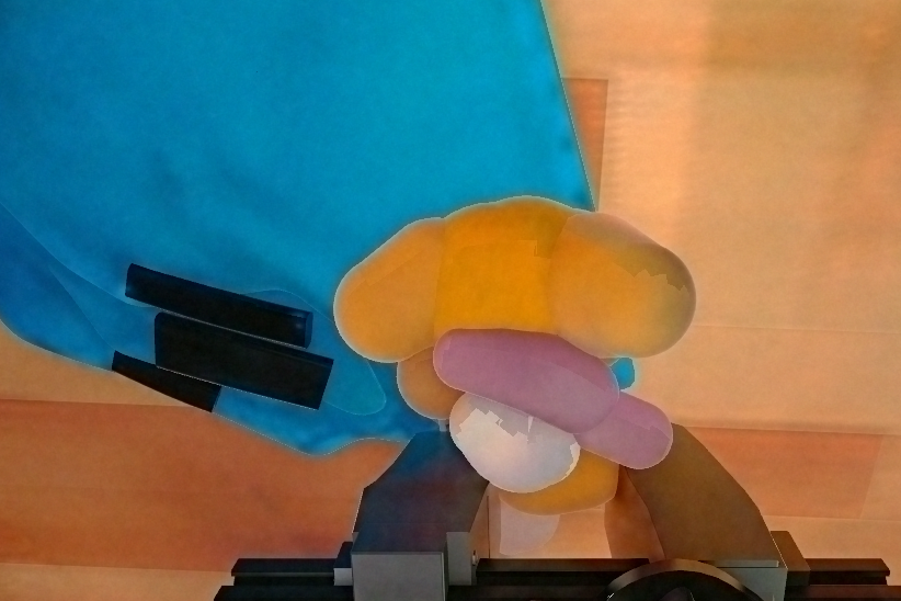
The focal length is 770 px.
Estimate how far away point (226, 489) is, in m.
0.224
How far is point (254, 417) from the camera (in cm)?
20.5
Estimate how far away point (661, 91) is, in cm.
17.2
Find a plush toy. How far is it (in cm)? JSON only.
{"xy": [572, 291], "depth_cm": 11.0}
